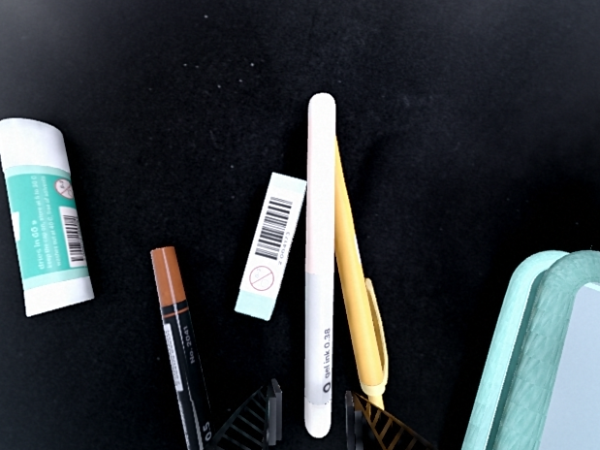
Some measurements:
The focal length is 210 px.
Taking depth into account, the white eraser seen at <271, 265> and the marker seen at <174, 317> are 4.7 centimeters apart.
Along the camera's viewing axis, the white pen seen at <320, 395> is 8.6 centimeters out.
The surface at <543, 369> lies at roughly 8.4 centimeters from the camera.
